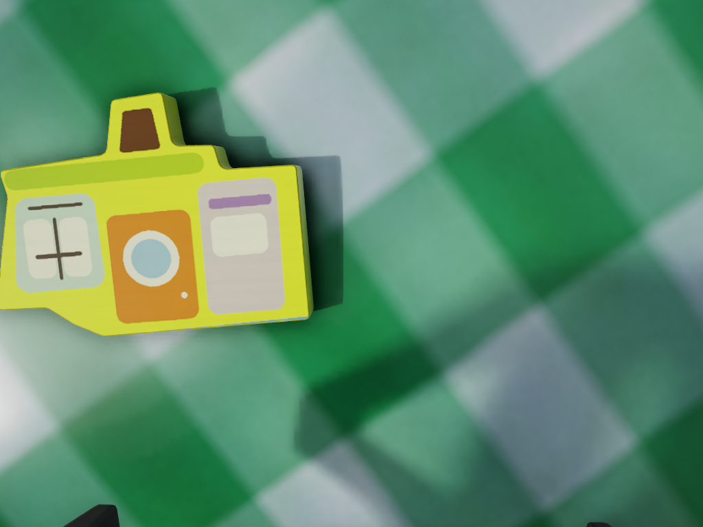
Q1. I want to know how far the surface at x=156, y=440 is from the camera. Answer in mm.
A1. I'd say 136mm.

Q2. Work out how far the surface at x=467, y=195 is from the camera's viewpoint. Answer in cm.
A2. It's roughly 13cm from the lens.

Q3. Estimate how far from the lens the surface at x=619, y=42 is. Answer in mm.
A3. Looks like 122mm.

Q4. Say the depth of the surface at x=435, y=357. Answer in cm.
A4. 13cm.

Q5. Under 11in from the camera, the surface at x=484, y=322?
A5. yes

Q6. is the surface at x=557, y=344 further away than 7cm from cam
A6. yes

